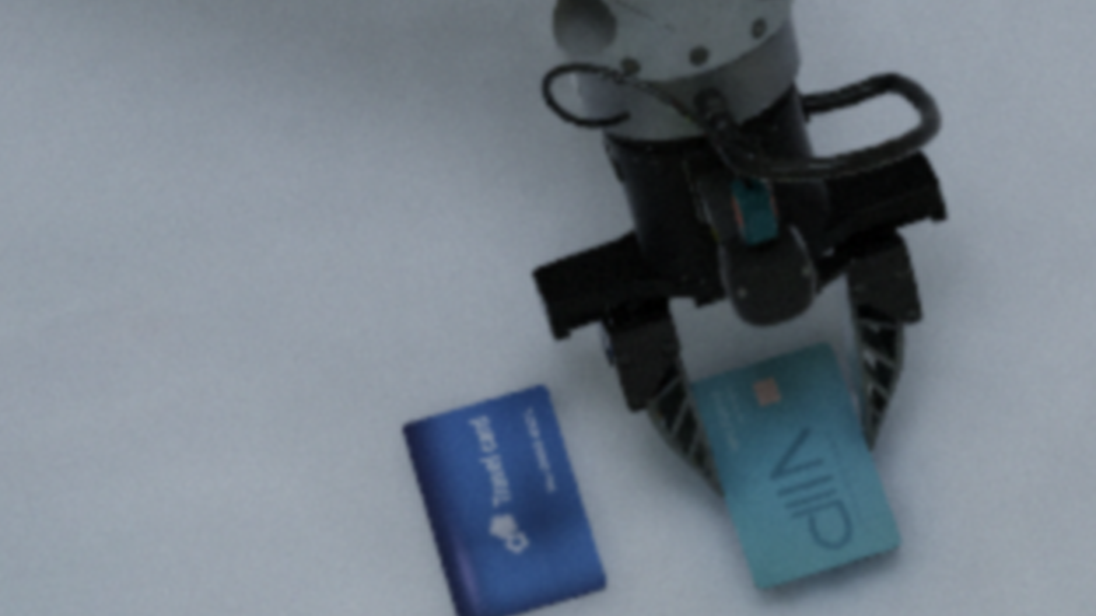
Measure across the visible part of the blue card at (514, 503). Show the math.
Actual size ≈ 5.4 cm
Edge pixels: (430, 528), (577, 485)
Size in pixels = √((577 - 430)² + (528 - 485)²) = 153 px
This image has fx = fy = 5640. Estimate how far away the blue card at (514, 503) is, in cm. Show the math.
Depth = focal length × actual size / size in pixels = 5640 × 5.4 / 153 = 199.1 cm
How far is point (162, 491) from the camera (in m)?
2.012
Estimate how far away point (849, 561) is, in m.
1.972
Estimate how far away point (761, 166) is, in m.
1.820
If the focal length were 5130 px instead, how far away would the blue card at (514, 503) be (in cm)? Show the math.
Depth = focal length × actual size / size in pixels = 5130 × 5.4 / 153 = 181.1 cm
